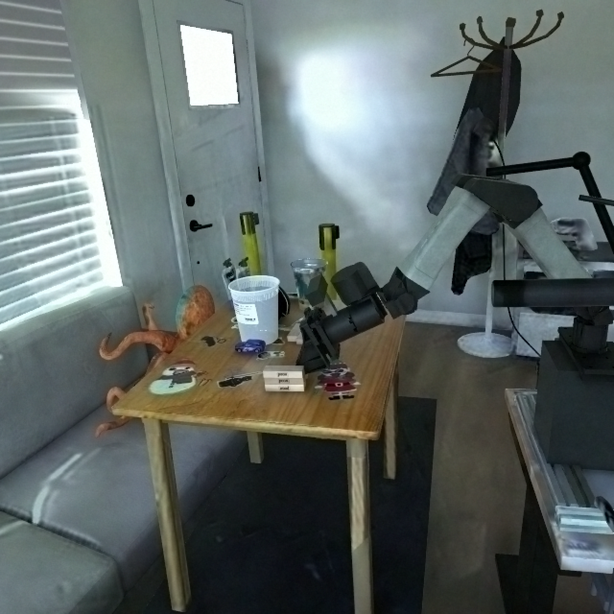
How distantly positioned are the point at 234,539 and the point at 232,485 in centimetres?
21.3

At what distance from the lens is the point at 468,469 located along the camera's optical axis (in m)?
2.193

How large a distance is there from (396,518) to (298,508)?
10.53 inches

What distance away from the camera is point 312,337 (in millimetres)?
982

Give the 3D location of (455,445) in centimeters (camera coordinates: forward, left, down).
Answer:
(234.9, -65.4, 61.2)

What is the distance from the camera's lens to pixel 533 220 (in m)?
0.932

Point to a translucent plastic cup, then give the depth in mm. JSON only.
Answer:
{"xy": [264, 296], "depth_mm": 1165}

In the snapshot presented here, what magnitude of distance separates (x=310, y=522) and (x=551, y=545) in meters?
0.623

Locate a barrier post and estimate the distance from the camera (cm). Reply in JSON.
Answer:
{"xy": [248, 223], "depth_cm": 255.1}

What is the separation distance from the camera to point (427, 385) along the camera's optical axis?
2859mm

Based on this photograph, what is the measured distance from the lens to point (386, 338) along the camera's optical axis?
1212 mm

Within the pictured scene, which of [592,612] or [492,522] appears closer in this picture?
[592,612]

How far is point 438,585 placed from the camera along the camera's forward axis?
1.681 m

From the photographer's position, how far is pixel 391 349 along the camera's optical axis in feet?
3.787

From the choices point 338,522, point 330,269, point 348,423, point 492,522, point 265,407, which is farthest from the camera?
point 330,269

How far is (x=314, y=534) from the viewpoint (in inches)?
54.37

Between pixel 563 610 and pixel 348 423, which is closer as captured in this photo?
pixel 348 423

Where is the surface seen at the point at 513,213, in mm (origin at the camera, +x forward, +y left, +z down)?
(912, -354, -160)

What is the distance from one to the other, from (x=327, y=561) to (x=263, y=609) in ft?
0.633
